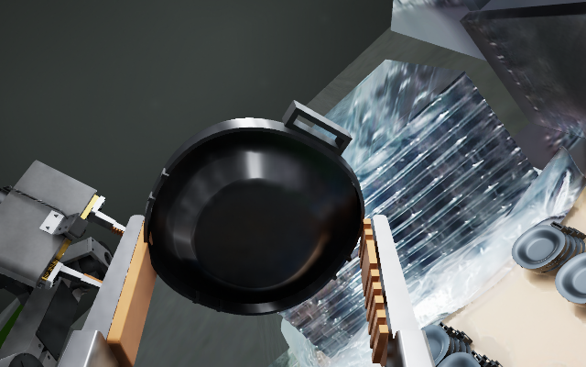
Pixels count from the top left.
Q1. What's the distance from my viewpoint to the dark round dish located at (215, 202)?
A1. 5 in.

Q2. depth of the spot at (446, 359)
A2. 21 in.

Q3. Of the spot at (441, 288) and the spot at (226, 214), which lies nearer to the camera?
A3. The spot at (226, 214).

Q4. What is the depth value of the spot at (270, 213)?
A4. 5 in.

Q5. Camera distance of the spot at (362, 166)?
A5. 23 in.

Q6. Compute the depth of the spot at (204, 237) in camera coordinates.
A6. 5 in.

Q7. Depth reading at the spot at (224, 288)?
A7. 6 in.

